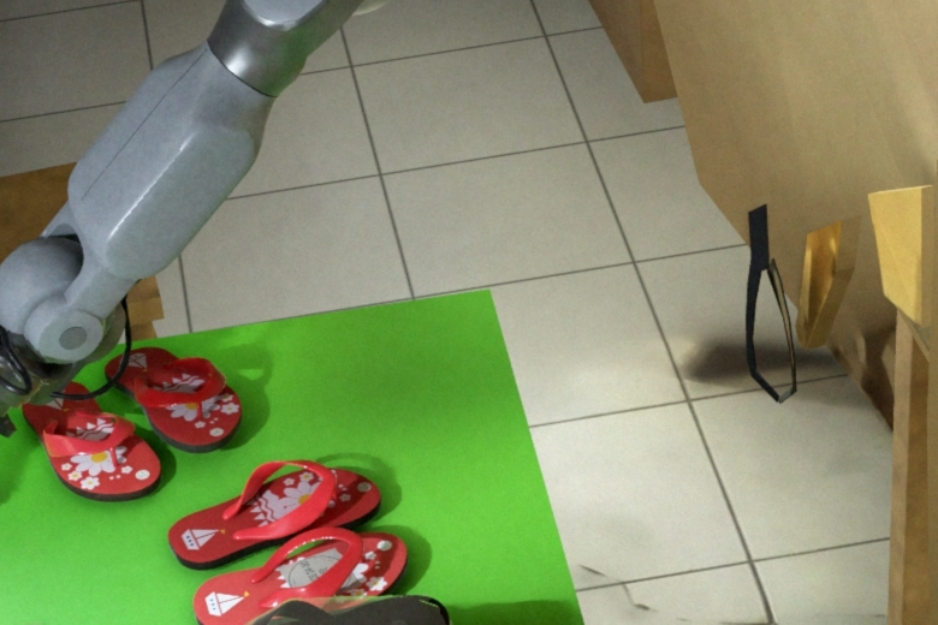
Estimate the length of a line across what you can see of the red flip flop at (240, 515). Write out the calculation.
Real size ≈ 16.8 cm
Edges: (167, 536), (367, 479)
Size in the image = √((367 − 167)² + (536 − 479)²) = 208 px
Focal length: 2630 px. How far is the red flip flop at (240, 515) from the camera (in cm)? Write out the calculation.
Distance = focal length × real size ÷ size in the image = 2630 × 16.8 ÷ 208 = 212.4 cm
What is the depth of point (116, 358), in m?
2.280
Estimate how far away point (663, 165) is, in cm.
373.7
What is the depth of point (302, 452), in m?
2.171
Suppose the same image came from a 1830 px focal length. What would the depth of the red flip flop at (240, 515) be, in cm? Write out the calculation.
Distance = focal length × real size ÷ size in the image = 1830 × 16.8 ÷ 208 = 147.8 cm
